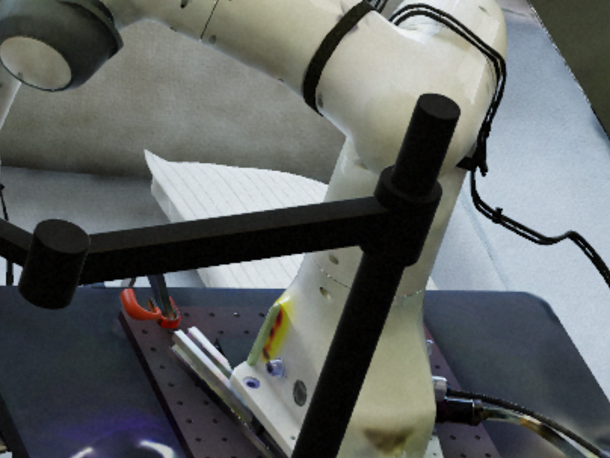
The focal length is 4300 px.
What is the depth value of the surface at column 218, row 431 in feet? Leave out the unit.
12.6
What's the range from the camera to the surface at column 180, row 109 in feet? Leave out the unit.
15.6
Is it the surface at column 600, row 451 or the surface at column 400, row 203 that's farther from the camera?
surface at column 600, row 451
